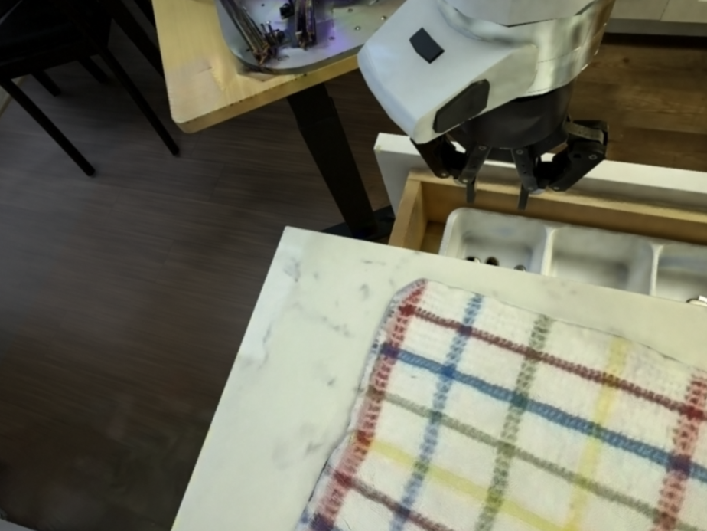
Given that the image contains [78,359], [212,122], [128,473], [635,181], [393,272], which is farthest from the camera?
[78,359]

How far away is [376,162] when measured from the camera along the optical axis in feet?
4.793

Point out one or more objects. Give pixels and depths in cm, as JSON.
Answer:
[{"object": "dining chair", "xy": [56, 23], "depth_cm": 131.1}]

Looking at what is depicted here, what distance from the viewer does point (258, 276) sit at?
4.623ft

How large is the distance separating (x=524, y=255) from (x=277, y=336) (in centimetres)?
28.7

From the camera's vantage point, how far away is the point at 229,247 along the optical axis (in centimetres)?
147.3

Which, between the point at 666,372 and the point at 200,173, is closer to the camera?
the point at 666,372

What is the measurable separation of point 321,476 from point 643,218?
34.1 cm

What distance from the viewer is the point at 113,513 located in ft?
4.101

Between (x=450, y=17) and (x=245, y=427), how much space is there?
0.276 m

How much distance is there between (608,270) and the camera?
0.455 m

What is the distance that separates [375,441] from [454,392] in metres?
0.058

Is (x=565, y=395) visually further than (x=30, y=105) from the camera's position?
No

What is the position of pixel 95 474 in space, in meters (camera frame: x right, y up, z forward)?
(-0.717, -0.581, 1.302)

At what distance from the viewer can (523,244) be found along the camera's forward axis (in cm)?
47.8

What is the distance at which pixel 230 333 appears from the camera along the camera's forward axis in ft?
4.467

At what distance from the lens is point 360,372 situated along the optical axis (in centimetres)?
30.8

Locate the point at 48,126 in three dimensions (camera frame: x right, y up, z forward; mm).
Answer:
(-1015, 464, 1554)
